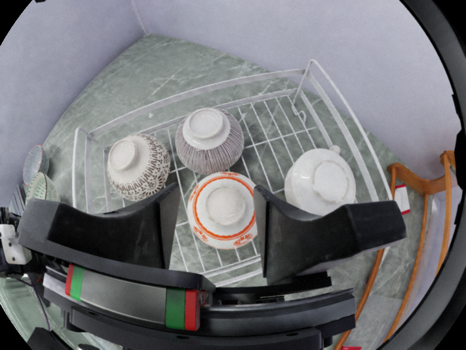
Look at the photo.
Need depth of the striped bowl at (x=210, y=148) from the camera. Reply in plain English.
Looks like 24.4 centimeters.
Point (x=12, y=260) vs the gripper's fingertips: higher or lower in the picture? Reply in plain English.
In the picture, point (x=12, y=260) appears lower than the gripper's fingertips.
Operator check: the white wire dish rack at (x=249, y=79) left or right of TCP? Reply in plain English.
My answer: right.
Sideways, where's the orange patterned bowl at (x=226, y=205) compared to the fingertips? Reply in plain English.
0.6 centimeters right, more or less.
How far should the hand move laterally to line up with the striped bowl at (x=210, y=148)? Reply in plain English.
About 1.7 centimeters left, I think.
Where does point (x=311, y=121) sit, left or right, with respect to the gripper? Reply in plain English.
Confirmed: right.
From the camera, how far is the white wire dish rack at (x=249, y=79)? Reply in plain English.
26.6 centimeters.
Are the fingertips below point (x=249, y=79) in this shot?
Yes.
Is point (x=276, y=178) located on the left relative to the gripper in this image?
no
